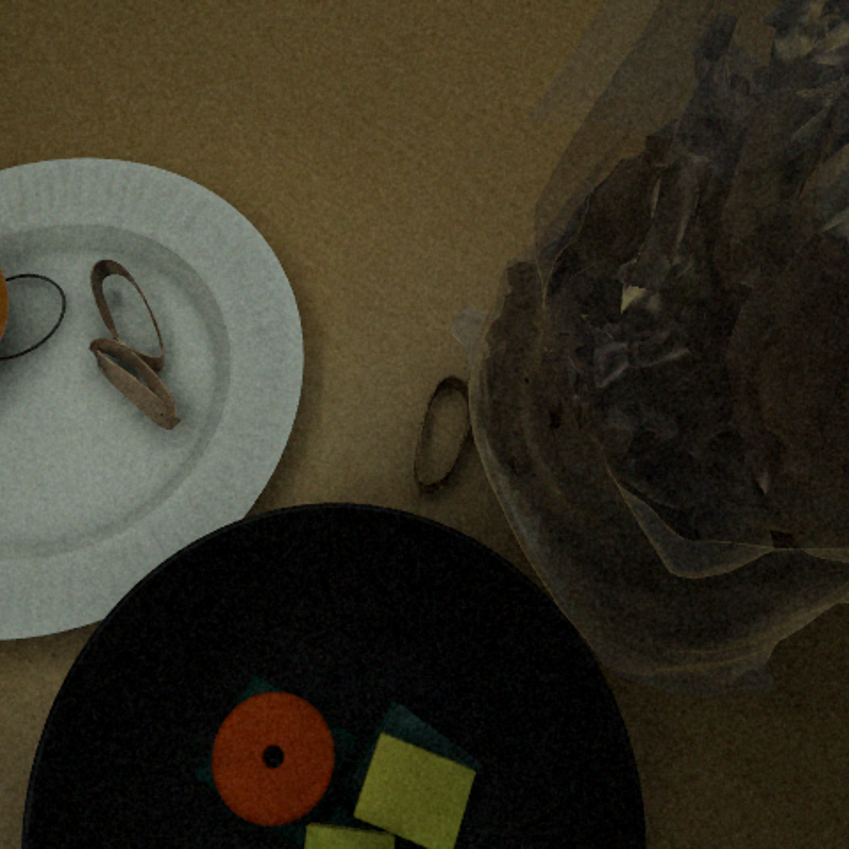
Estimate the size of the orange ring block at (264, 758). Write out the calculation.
Actual span ~ 3.8 cm
Edge pixels: (212, 758), (333, 758)
Apparent span = 333 - 212 = 121 px
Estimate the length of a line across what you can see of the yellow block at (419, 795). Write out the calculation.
Actual span ~ 3.1 cm
Edge pixels: (366, 774), (463, 813)
Apparent span = sqrt((463 - 366)**2 + (813 - 774)**2) = 105 px
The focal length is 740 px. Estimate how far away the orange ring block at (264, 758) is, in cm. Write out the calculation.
Depth = focal length * actual span / apparent span = 740 * 3.8 / 121 = 23.2 cm
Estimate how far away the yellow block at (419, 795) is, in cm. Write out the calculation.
Depth = focal length * actual span / apparent span = 740 * 3.1 / 105 = 21.8 cm
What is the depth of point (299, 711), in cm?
23.8
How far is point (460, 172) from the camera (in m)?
0.383
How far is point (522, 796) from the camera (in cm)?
25.3
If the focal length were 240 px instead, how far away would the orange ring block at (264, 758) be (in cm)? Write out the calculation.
Depth = focal length * actual span / apparent span = 240 * 3.8 / 121 = 7.5 cm
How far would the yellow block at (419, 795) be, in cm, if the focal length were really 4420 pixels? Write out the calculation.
Depth = focal length * actual span / apparent span = 4420 * 3.1 / 105 = 130.5 cm
